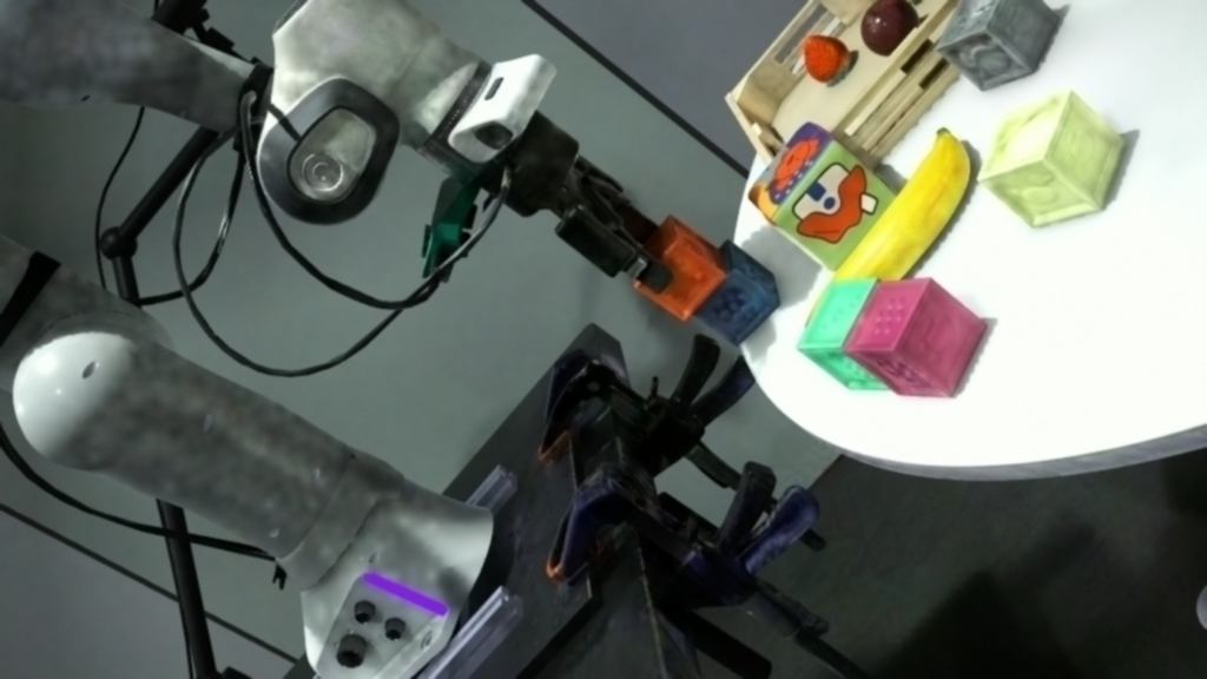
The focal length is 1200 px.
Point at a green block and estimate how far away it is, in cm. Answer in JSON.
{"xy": [825, 354], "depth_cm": 80.1}
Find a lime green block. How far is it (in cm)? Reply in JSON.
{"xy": [1026, 157], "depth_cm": 72.1}
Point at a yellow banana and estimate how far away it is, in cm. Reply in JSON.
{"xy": [881, 252], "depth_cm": 84.3}
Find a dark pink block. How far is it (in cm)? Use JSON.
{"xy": [901, 344], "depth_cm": 71.7}
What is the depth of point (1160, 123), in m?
0.72
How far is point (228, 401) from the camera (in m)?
0.94
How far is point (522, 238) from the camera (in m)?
1.95
